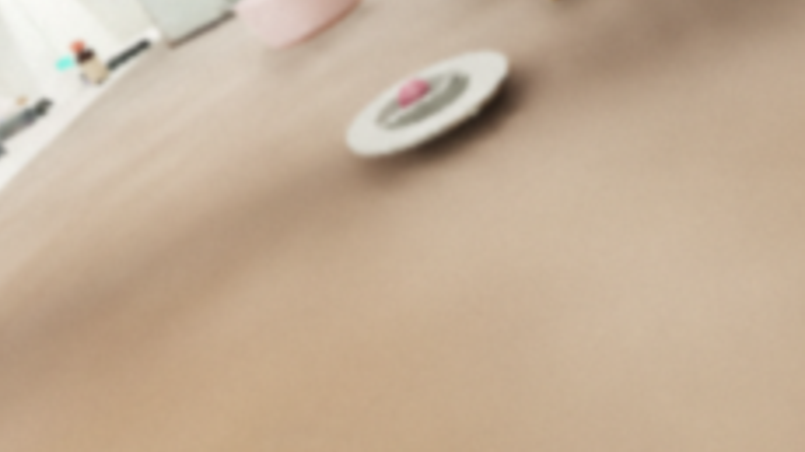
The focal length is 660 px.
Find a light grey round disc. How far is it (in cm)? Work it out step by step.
Position in the image: (460, 85)
Edges: (350, 143), (507, 64)
Span in the image = √((507 − 350)² + (143 − 64)²) = 176 px
Real span ≈ 7.1 cm
Depth = focal length × real span / span in the image = 660 × 7.1 / 176 = 26.6 cm
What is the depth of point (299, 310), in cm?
21.2
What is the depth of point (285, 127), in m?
0.39
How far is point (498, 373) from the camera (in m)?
0.15
